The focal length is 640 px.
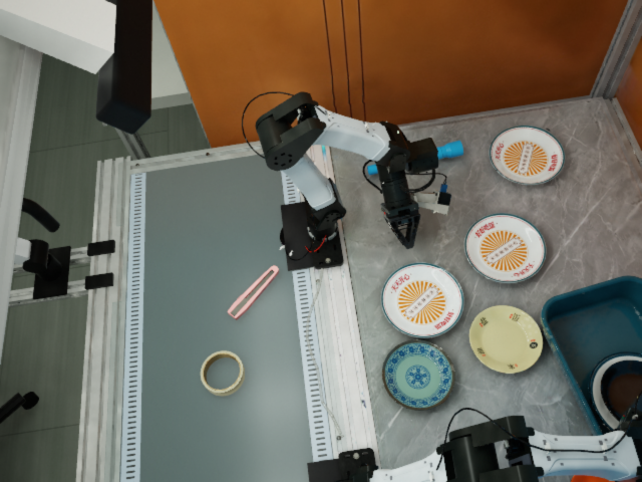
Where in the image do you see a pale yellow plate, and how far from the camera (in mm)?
[501, 341], 1327 mm

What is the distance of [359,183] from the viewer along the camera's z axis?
1.56 meters

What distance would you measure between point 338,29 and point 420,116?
1.275 ft

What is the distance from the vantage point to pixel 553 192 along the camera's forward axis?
150.0 centimetres

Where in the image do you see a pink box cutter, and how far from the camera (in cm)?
[248,297], 142.8 cm

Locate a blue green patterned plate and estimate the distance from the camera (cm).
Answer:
(430, 369), 131.3 cm

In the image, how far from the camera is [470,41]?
146.6cm

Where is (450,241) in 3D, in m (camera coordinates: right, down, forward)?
(0.298, 0.001, 1.461)

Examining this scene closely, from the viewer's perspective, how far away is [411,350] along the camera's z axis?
132.9 cm

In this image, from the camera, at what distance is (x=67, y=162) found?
8.753ft

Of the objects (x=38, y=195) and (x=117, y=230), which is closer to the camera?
(x=117, y=230)

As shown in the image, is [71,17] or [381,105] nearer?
[71,17]

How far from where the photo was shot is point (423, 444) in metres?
1.25

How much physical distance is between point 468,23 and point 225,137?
0.67 meters

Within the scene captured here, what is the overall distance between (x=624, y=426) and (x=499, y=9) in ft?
2.96

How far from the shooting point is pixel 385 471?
104.7 cm

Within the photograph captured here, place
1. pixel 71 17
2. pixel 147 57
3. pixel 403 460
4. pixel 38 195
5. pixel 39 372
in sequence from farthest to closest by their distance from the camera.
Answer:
pixel 38 195
pixel 39 372
pixel 403 460
pixel 147 57
pixel 71 17

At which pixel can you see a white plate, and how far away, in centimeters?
[414, 300], 139.0 centimeters

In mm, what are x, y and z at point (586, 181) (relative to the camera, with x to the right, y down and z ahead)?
(629, -141, 1507)

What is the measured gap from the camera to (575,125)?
159.0 centimetres

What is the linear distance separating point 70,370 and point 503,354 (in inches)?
60.93
